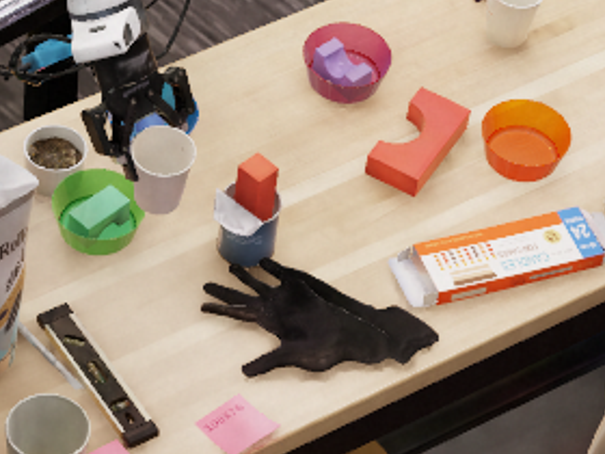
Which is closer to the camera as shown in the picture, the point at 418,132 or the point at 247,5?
the point at 418,132

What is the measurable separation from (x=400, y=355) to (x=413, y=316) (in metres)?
0.074

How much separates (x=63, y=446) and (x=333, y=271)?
1.522 feet

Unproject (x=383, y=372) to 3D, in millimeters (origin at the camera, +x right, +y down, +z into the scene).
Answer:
(100, 179, 3758)

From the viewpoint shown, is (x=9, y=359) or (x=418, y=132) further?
(x=418, y=132)

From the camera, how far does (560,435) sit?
4995 millimetres

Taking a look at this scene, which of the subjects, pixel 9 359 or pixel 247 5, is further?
pixel 247 5

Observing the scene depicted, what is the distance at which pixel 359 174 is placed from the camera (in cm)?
396.9

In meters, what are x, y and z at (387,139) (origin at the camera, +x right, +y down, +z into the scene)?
(0.112, -0.115, 4.015)

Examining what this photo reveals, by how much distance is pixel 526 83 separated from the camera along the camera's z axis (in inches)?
161.74

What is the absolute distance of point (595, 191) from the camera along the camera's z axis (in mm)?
3992

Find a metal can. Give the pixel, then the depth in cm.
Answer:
(236, 238), 380.7 cm

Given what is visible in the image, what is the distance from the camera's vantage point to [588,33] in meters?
4.183

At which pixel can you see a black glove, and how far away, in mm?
(305, 301), 3777 mm

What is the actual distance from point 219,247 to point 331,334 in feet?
0.654

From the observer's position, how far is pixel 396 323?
3800 millimetres

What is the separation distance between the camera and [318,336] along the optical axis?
3.753m

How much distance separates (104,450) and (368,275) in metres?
0.440

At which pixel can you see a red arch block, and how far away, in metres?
(409, 163), 3.942 metres

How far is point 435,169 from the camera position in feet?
13.070
